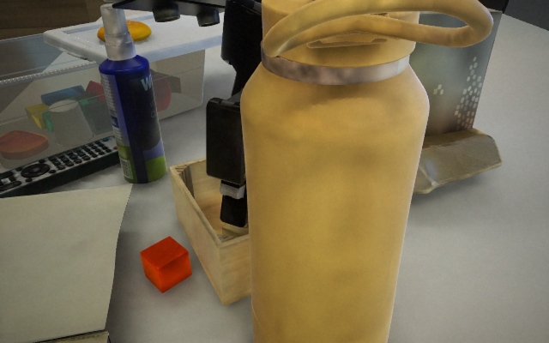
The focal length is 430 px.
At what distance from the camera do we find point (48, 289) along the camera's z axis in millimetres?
300

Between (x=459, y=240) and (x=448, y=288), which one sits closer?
(x=448, y=288)

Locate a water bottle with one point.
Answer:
(349, 160)

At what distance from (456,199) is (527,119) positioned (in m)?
0.265

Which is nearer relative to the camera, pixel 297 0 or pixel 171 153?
pixel 297 0

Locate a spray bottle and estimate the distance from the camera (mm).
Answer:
(136,125), 455 mm

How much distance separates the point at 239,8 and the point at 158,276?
213 mm

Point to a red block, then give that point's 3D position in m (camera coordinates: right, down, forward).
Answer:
[165, 259], at (-0.088, 0.071, 0.343)

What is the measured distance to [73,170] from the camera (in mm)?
489

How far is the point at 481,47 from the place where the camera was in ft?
1.452

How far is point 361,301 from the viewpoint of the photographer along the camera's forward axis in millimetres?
225

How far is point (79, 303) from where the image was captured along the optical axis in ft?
0.944

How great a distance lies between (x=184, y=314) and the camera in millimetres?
332

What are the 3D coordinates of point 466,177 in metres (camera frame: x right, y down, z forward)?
(0.195, 0.006, 0.434)

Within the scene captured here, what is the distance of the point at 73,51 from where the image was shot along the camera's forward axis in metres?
0.554

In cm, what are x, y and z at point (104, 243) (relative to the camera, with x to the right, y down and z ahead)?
(-13.6, 5.7, 34.2)

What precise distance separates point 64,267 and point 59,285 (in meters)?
0.019

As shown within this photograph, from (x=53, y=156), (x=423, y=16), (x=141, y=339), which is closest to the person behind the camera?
(x=141, y=339)

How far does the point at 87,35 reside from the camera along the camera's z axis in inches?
24.20

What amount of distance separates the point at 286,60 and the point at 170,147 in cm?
42.1
